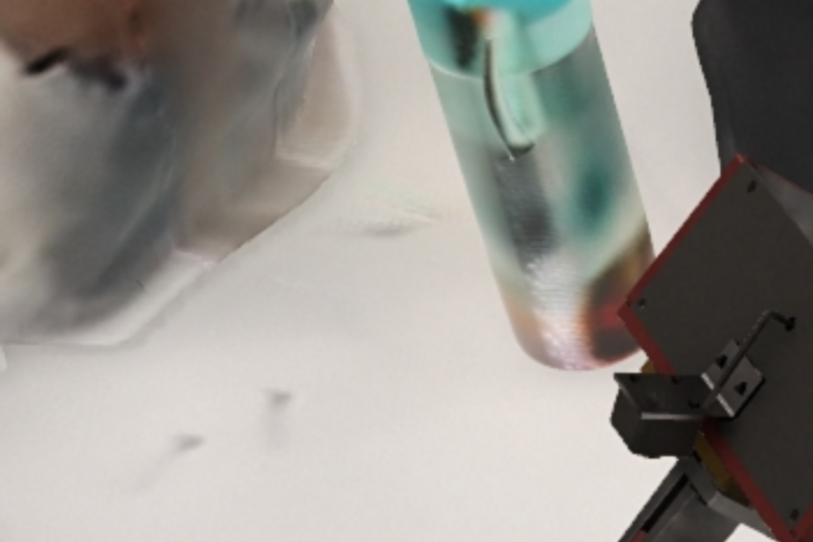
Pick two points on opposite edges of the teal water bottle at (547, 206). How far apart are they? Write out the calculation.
Actual span ≈ 7.1 cm
Edge pixels: (477, 226), (636, 182)
Apparent span = √((636 - 477)² + (226 - 182)²) = 165 px
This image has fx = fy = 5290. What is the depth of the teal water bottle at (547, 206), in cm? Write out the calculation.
Depth = focal length × actual span / apparent span = 5290 × 7.1 / 165 = 227.6 cm
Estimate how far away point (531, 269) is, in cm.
225.6
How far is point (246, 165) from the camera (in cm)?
242.2
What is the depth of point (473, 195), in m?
2.249
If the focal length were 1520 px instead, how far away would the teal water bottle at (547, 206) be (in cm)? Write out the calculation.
Depth = focal length × actual span / apparent span = 1520 × 7.1 / 165 = 65.4 cm
